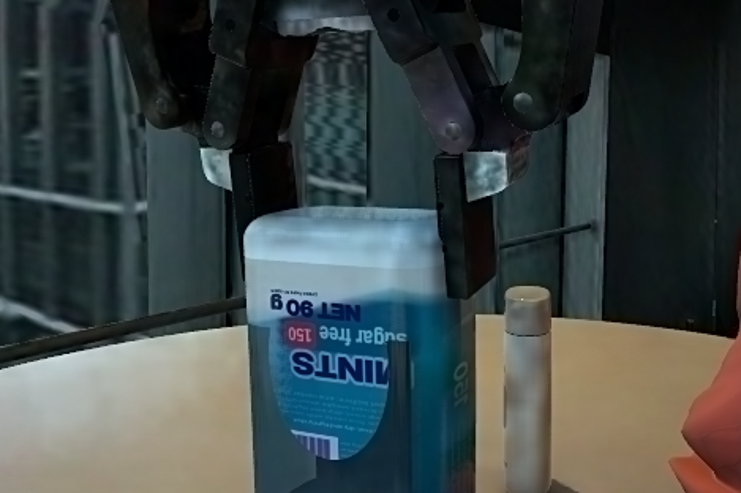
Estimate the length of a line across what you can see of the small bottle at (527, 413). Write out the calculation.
True size ~ 2.8 cm
Opposite edges: (502, 413), (551, 413)
Size in pixels = 551 - 502 = 49 px
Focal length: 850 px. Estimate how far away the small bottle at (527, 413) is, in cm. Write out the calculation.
Depth = focal length * true size / size in pixels = 850 * 2.8 / 49 = 48.6 cm
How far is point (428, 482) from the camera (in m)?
0.218
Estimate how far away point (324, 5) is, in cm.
21.2
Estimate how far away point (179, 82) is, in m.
0.238
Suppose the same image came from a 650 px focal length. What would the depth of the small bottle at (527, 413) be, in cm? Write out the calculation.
Depth = focal length * true size / size in pixels = 650 * 2.8 / 49 = 37.1 cm
